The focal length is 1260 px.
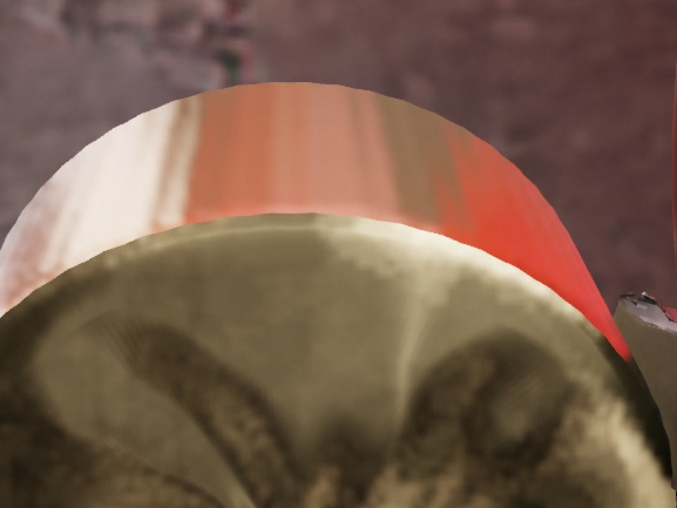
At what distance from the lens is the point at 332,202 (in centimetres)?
6.9

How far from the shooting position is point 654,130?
36.6cm

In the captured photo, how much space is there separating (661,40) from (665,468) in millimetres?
294

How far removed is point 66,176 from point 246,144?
0.051ft

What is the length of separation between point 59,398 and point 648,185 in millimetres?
322

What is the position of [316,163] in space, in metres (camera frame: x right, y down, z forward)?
(-0.001, -0.005, 0.074)

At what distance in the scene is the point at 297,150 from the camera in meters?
0.075

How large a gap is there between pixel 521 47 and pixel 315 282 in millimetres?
294

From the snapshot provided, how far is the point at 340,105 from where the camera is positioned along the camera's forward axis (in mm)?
83

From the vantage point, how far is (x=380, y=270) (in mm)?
69

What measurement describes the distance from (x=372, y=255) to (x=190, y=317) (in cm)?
1.1

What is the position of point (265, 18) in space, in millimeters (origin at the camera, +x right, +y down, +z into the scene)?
(-20, -64, 345)

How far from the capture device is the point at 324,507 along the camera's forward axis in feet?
0.243

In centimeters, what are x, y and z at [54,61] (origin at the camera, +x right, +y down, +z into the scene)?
(-7.9, -5.3, 34.9)

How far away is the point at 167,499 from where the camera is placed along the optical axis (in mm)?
74

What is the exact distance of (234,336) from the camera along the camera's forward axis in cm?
6.9

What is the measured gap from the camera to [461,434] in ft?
0.240
